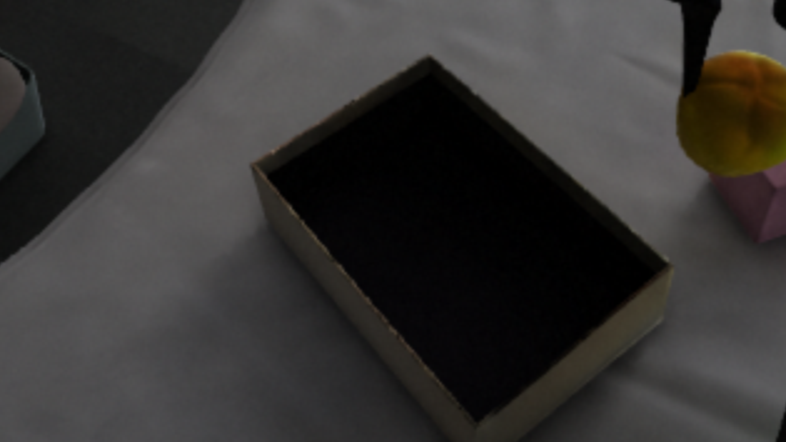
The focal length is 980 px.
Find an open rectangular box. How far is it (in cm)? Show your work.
Location: (432, 278)
Endpoints: (351, 100), (586, 383)
Apparent size = √((586 - 351)² + (383 - 100)²) = 368 px
True size ≈ 24.8 cm
Depth = focal length · true size / apparent size = 980 · 24.8 / 368 = 66.0 cm
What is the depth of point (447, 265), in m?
0.67
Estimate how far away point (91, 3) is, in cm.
205.0
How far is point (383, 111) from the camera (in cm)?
71.9
